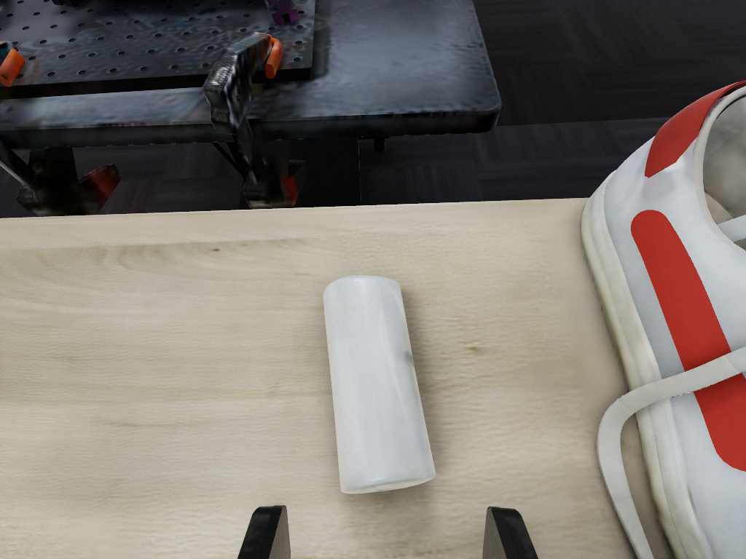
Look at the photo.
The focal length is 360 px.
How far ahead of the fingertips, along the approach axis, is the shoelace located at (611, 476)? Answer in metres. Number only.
0.041
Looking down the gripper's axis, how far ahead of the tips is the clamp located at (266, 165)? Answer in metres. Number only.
0.262
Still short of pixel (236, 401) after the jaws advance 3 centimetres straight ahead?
yes
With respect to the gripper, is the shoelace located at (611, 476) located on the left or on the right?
right
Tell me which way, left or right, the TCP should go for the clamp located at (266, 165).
left
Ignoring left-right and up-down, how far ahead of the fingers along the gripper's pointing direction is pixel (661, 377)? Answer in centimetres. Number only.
5.2
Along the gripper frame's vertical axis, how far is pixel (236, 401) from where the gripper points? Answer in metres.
down: 0.010
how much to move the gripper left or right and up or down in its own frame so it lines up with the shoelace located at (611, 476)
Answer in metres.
right: 0.090 and down: 0.026
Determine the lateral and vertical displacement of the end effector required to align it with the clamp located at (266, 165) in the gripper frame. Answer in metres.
left: 0.096 and up: 0.093
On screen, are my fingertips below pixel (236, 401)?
yes
